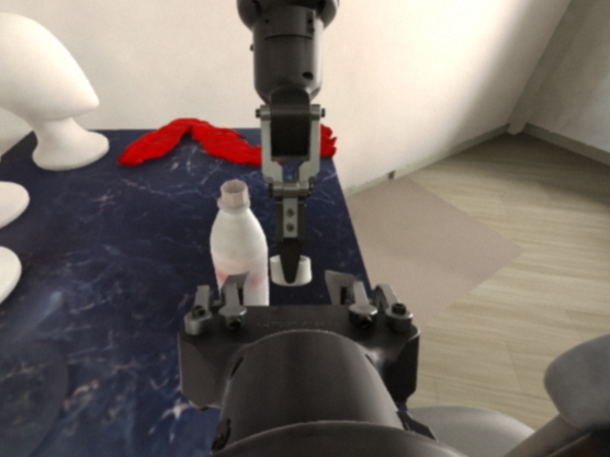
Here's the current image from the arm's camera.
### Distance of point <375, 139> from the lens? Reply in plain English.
That's 172.4 cm.

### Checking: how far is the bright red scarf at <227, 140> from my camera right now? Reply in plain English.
75.0 cm from the camera.

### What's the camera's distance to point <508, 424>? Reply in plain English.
Somewhere near 79.5 cm.

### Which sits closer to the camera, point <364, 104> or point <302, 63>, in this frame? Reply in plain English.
Point <302, 63>.

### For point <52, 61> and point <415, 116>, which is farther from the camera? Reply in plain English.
The more distant is point <415, 116>.

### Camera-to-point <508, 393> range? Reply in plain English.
Roughly 110.0 cm from the viewpoint.

